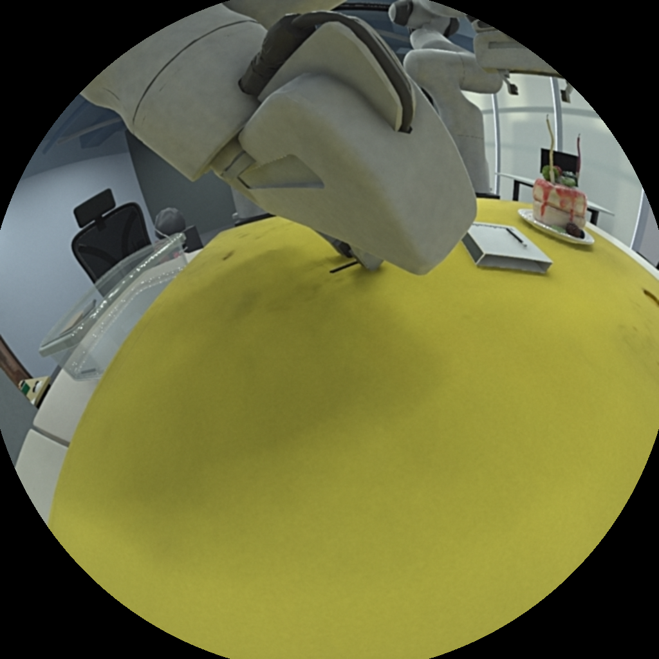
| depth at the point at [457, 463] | 61 millimetres |
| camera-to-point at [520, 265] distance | 140 millimetres |
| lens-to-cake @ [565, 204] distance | 154 millimetres |
